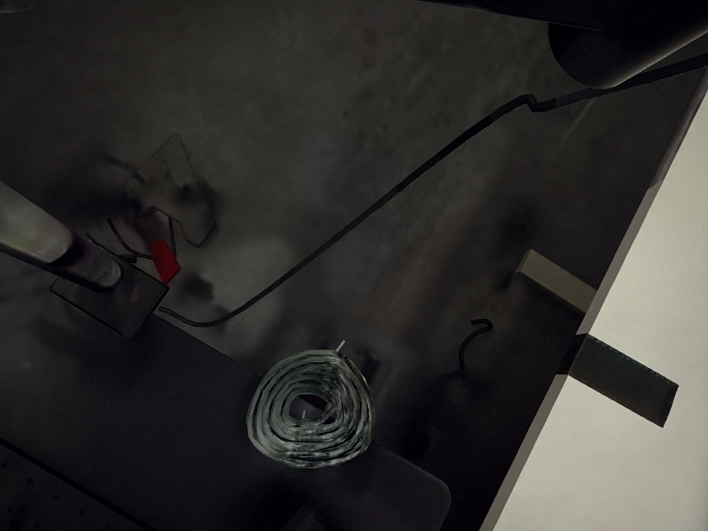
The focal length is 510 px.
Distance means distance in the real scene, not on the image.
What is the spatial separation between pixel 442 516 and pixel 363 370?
785 millimetres

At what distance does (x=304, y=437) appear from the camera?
471 millimetres

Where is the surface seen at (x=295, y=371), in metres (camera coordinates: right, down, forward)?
(-0.055, 0.099, 0.481)

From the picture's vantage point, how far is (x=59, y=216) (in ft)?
4.090

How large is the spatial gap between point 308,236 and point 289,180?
0.158 m

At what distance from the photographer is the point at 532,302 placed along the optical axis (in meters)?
1.360

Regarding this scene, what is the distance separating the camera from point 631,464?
525mm

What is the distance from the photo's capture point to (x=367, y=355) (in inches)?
50.21

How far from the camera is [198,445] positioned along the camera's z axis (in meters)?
0.469

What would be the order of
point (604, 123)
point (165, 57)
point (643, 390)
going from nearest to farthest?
point (643, 390)
point (165, 57)
point (604, 123)

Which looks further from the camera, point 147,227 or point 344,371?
point 147,227

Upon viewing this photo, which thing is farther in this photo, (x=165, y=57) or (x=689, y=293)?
(x=165, y=57)

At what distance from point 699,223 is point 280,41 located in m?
1.172

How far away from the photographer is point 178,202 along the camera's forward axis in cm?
126.1

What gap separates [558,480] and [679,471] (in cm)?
13.4

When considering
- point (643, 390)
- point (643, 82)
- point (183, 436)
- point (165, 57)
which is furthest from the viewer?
point (165, 57)

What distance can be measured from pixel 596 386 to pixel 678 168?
11.08 inches

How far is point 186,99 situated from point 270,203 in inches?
14.09

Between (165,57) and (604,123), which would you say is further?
(604,123)

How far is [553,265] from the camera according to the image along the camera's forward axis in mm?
1282

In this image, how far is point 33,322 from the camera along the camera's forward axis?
1.550 ft

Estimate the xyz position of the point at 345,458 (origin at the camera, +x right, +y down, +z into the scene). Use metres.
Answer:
(-0.008, 0.177, 0.472)

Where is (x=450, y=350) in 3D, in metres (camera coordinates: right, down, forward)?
(0.244, 0.216, 1.305)
